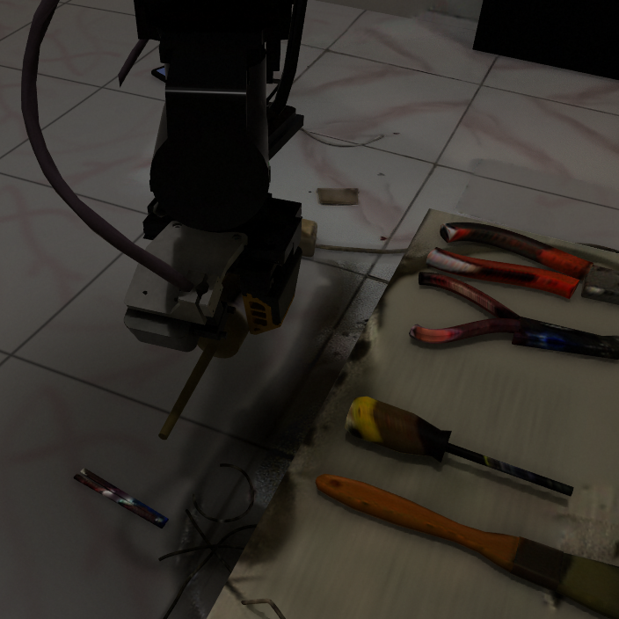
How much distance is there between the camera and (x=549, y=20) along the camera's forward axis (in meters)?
1.368

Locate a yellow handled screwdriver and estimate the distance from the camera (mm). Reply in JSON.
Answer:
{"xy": [363, 420], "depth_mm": 434}

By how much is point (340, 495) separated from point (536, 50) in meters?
1.251

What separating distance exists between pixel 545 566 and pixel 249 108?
0.290 m

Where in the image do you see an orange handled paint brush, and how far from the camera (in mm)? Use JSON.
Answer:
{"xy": [561, 577], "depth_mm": 371}

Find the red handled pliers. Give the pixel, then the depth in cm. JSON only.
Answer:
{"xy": [598, 345], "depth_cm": 52.3}

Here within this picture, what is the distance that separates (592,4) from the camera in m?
1.326

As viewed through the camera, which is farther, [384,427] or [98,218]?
[384,427]

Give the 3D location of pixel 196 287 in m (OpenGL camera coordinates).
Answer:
(-0.062, 0.012, -0.373)

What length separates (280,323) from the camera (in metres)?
0.478

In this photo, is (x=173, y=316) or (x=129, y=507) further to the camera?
(x=129, y=507)

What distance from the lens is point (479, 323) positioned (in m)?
0.530

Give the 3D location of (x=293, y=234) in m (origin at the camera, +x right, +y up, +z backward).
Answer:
(-0.011, 0.047, -0.436)

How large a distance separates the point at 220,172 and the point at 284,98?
0.057 metres

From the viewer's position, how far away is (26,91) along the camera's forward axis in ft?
1.046

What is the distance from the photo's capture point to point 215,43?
0.341m

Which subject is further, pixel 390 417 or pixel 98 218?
pixel 390 417

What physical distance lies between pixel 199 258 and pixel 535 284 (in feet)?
1.021

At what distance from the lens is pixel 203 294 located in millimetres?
381

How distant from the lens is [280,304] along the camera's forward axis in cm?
46.1
